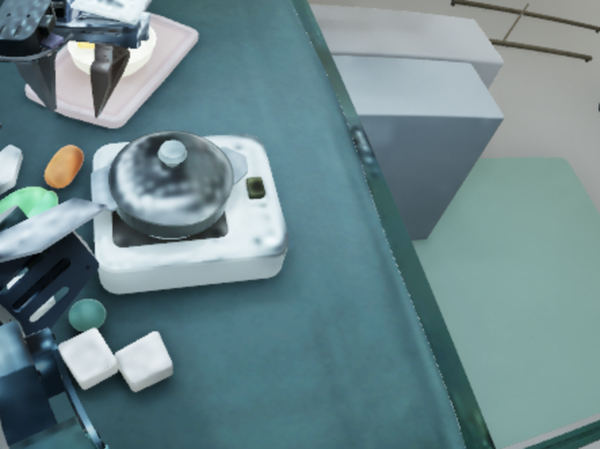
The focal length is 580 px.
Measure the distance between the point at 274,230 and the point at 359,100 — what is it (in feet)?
2.255

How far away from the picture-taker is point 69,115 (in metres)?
0.652

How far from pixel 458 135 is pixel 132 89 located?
82.1cm

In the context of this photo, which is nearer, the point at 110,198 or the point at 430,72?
the point at 110,198

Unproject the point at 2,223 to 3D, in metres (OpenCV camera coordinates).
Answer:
(-0.183, -0.004, 0.324)

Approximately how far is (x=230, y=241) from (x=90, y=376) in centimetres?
17.9

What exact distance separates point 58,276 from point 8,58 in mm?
195

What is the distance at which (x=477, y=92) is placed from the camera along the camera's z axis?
1293 millimetres

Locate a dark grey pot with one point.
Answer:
(157,231)

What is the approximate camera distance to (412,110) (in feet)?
3.919

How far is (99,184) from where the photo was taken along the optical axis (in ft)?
1.665

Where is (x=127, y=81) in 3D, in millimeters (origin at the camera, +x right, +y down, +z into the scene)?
(-218, -181, 696)

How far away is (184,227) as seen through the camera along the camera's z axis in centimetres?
50.1

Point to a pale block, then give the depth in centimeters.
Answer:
[99,359], 46.9 centimeters

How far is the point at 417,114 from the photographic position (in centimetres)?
119.2

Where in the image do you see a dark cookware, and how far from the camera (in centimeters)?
[178, 185], 50.4 centimeters

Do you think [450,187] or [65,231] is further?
[450,187]

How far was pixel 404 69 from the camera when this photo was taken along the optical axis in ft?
4.199

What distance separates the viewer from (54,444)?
21.5 centimetres
